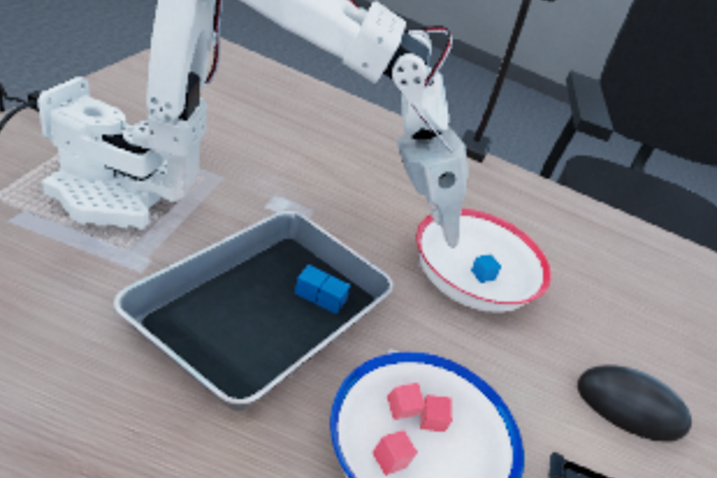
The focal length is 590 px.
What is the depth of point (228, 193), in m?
0.593
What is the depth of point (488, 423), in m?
0.457
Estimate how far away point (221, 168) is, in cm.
62.0
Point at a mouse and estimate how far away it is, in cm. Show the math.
Location: (664, 416)
Edge pixels: (580, 374), (690, 429)
Size in the image = √((690 - 580)² + (429 - 374)²) = 123 px
Actual size ≈ 10.6 cm
Depth = focal length × actual size / size in the image = 590 × 10.6 / 123 = 50.8 cm
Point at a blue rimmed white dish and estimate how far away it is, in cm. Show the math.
Location: (481, 439)
Edge pixels: (331, 440), (521, 440)
Size in the image = 521 - 331 = 190 px
Actual size ≈ 14.1 cm
Depth = focal length × actual size / size in the image = 590 × 14.1 / 190 = 43.8 cm
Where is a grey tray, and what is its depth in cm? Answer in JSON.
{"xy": [135, 307], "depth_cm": 44.8}
